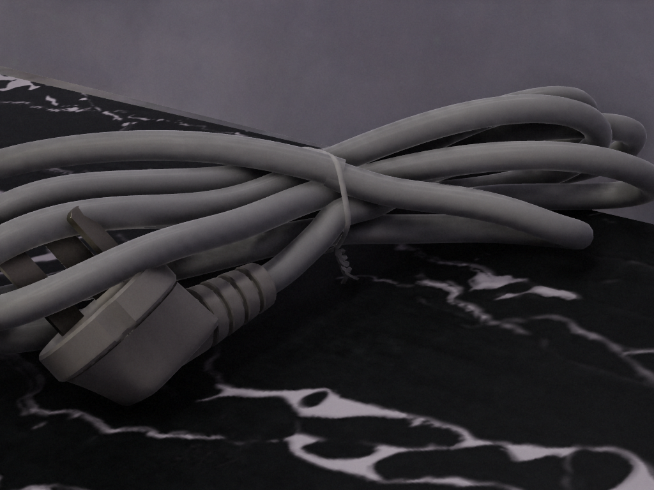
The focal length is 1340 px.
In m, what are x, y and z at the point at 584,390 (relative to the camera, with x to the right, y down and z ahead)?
(0.053, 0.030, 0.277)

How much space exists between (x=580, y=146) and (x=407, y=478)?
0.348 feet

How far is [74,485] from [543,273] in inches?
5.06

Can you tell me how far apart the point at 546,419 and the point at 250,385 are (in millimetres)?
63

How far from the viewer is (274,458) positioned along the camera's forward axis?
0.26m

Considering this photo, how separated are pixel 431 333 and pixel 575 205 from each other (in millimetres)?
73

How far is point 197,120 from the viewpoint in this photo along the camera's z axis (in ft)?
1.44

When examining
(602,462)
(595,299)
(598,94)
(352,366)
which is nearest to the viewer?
(602,462)

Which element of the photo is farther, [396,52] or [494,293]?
[396,52]

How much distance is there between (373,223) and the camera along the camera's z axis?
31.8 cm

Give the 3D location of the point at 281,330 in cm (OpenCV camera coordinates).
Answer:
(-1.1, 2.0, 30.8)

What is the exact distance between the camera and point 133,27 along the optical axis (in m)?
0.52

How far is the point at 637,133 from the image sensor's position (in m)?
0.36

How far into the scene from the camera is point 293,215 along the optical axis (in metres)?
0.30

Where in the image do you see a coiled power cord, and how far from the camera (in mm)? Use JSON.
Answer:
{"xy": [122, 332], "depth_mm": 265}

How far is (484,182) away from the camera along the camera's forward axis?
1.163 ft

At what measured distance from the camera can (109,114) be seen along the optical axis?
0.45 meters

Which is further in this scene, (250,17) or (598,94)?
(250,17)
